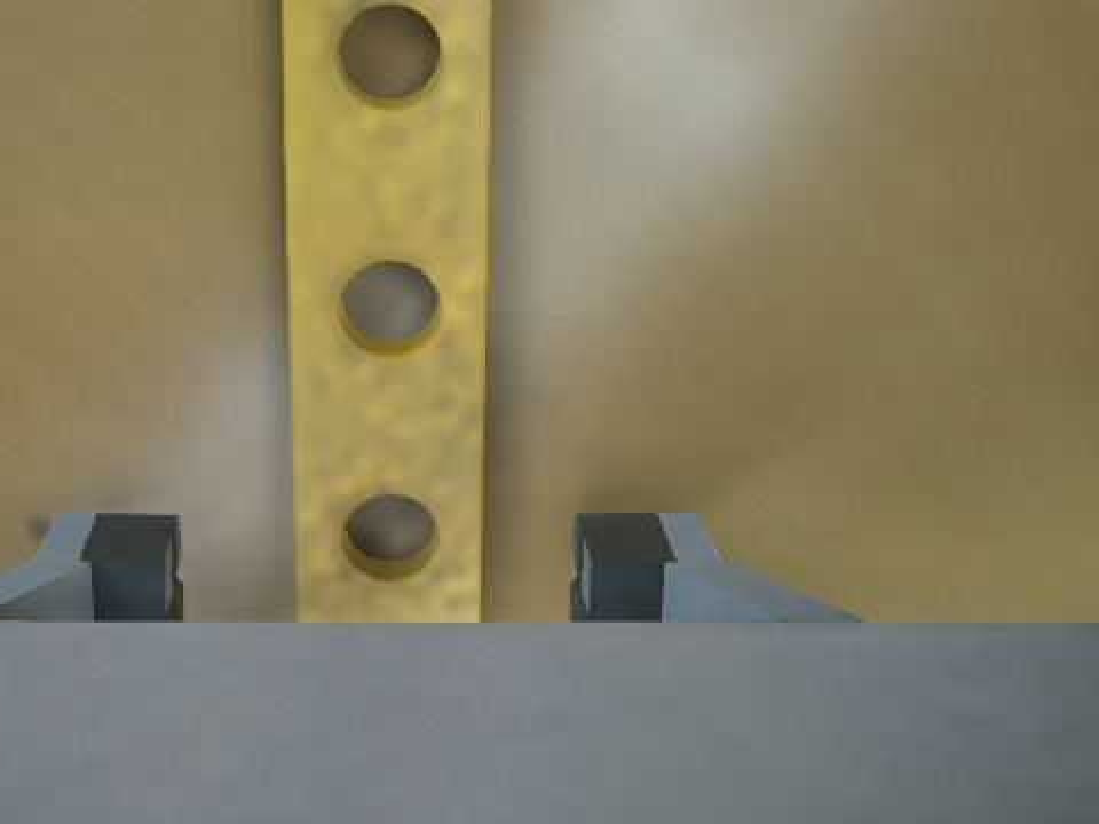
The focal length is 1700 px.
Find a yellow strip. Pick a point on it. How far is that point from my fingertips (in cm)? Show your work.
Where the fingertips would meet: pixel (376, 563), depth ~ 20.9 cm
Yellow strip: pixel (351, 401), depth ~ 20.7 cm
Ahead = object depth - fingertip depth = 20.7 - 20.9 = -0.2 cm
Right of the fingertips ~ -0.3 cm
Down from the fingertips ~ -2.0 cm
Distance = sqrt(ahead**2 + right**2 + down**2) = sqrt((-0.2)**2 + (-0.3)**2 + (-2.0)**2) = 2.0 cm
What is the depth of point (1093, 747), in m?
0.134
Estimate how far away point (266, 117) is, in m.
0.201
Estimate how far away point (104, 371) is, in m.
0.212
